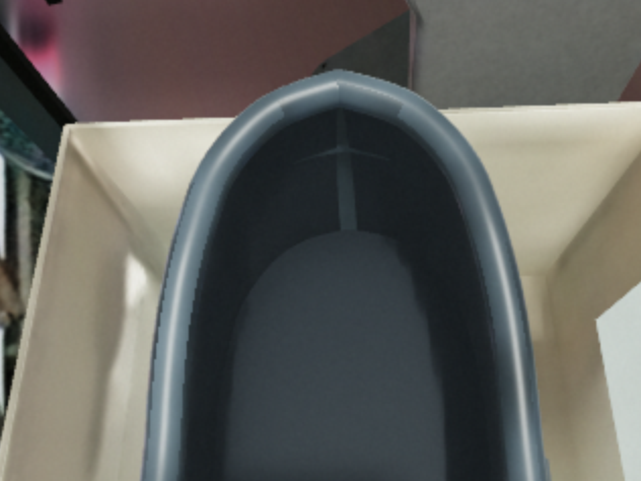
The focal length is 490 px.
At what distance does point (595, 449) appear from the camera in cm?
15.2

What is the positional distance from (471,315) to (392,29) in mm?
757

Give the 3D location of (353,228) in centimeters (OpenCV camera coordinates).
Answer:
(1.1, -0.1, 13.7)

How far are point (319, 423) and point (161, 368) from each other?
0.159 feet

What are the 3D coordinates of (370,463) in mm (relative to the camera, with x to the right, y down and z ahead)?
(12, 53, 105)

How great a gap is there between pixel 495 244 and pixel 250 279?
2.67 inches

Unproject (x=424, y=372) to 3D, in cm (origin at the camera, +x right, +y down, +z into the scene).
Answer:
(2.7, 3.4, 11.4)

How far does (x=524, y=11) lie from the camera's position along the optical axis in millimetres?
343

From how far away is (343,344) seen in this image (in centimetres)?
12.0

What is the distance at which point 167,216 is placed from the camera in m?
0.18

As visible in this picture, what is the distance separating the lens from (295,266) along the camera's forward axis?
0.13 meters

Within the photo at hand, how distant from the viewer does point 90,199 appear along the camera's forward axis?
0.481 ft

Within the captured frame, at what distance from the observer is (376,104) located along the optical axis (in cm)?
9.3

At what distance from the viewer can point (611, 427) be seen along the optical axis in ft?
0.47

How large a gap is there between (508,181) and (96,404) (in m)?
0.14

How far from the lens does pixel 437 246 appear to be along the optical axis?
4.72 inches
